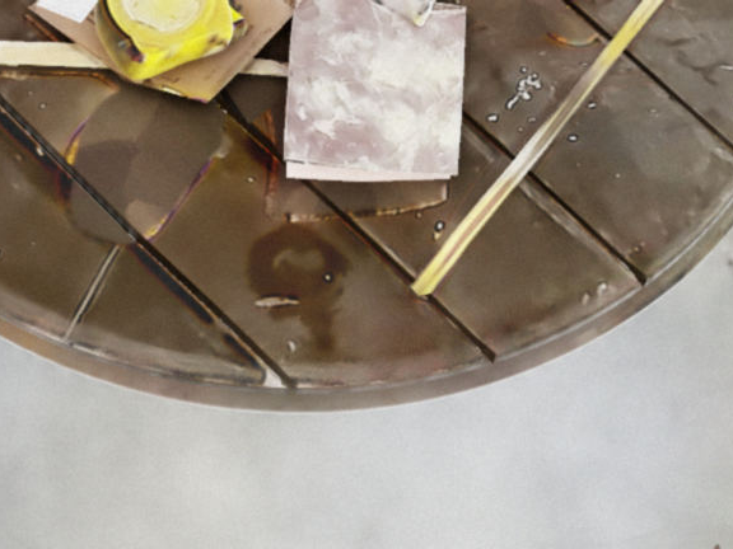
> If I drew a straight line from the folded purple sandpaper at x=373, y=108 to the wooden stick at x=80, y=59, how long would it be?
[A] 7.5 inches
[B] 13.3 inches
[C] 23.9 inches
[A] 7.5 inches
> If I drew a straight line from the spot at pixel x=178, y=64 to the yellow strip at x=481, y=212, how long would it be?
[A] 14.0 inches
[B] 8.4 inches
[B] 8.4 inches
> If I drew a straight line from the spot at pixel x=153, y=48 to the spot at pixel x=223, y=61, how long would it be?
[A] 2.1 inches
[B] 3.9 inches
[C] 0.6 inches
[D] 1.1 inches
[A] 2.1 inches
> If I drew a straight line from the spot at pixel x=418, y=115 to the spot at pixel x=379, y=12, how long would it be?
[A] 1.5 inches
[B] 3.1 inches
[C] 6.3 inches
[D] 12.9 inches
[B] 3.1 inches
> If I drew a straight line from the spot at pixel x=356, y=41 to the spot at pixel x=307, y=107, how long would it be?
[A] 2.5 inches
[B] 4.7 inches
[C] 8.7 inches
[A] 2.5 inches
> So how far away from us is the yellow strip at x=481, y=212 in this picture?
[A] 45.9 inches
[B] 27.5 inches
[A] 45.9 inches
> Estimate the camera's range to the folded purple sandpaper at x=373, y=108.
[A] 31.4 inches
[B] 45.7 inches
[B] 45.7 inches
> More than 30 inches between the camera and the spot at pixel x=307, y=107?
[A] No
[B] Yes
[B] Yes
